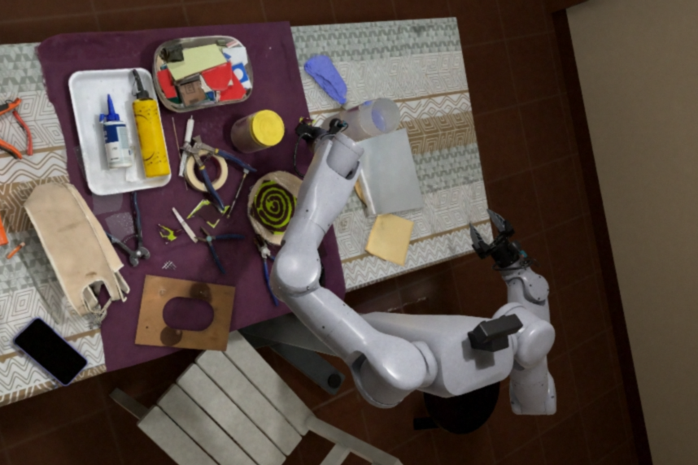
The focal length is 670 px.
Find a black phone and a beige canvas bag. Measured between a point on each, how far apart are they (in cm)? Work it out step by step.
Black phone: pixel (54, 355), depth: about 149.2 cm
Beige canvas bag: pixel (71, 258), depth: about 145.1 cm
Offset in the image plane: about 22.6 cm
Depth offset = 149.2 - 145.1 = 4.1 cm
Total distance = sqrt(offset in the image plane^2 + depth offset^2) = sqrt(22.6^2 + 4.1^2) = 23.0 cm
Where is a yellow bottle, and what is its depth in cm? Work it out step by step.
Pixel: (151, 123)
Edge pixels: (143, 98), (158, 177)
Size in the image = sqrt((158 - 143)^2 + (177 - 98)^2) = 80 px
True size: about 18.6 cm
Distance from the camera = focal length * true size / size in the image = 670 * 18.6 / 80 = 155.8 cm
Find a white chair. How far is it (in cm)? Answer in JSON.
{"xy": [272, 388], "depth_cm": 212.0}
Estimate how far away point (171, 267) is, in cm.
164.2
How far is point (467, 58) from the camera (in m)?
3.190
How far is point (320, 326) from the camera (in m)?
1.358
